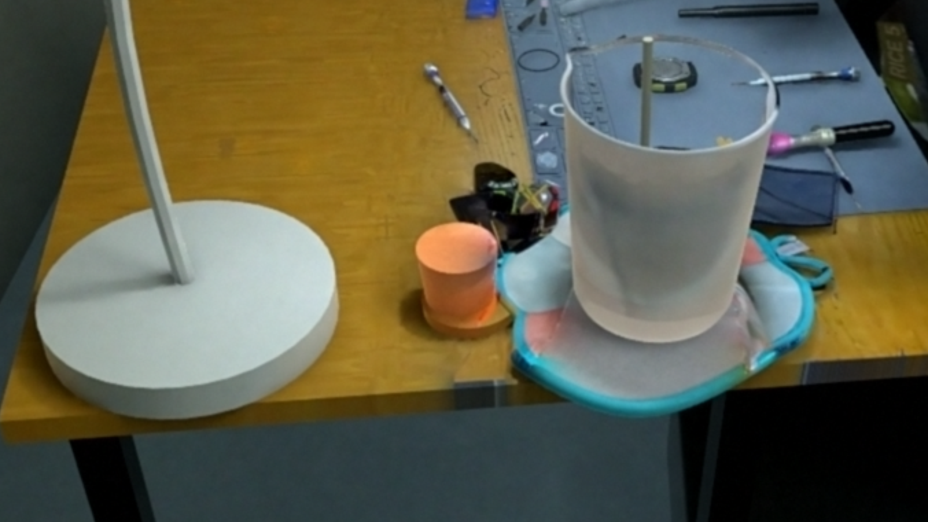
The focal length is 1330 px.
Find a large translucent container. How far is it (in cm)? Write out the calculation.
Location: (678, 230)
Edges: (669, 36), (669, 341)
Span in pixels = 341 - 36 = 305 px
Actual span ≈ 17.7 cm
Depth = focal length * actual span / span in pixels = 1330 * 17.7 / 305 = 77.2 cm
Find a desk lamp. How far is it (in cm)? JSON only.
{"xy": [118, 330], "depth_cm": 74.9}
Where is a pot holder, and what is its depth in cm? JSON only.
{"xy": [626, 389], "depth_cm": 75.2}
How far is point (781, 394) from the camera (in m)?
1.56
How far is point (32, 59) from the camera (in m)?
2.10
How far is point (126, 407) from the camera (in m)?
0.73
